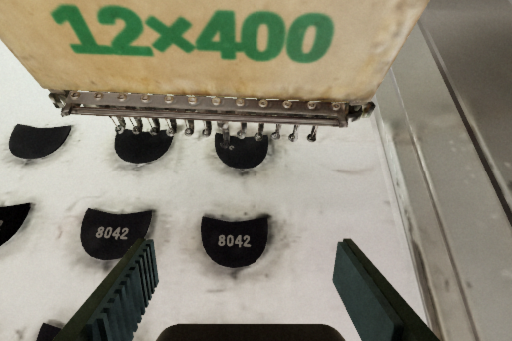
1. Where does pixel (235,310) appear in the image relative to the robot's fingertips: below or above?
below
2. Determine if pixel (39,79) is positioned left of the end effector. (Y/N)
Y
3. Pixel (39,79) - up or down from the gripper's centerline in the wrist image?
up
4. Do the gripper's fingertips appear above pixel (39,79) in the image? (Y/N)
N
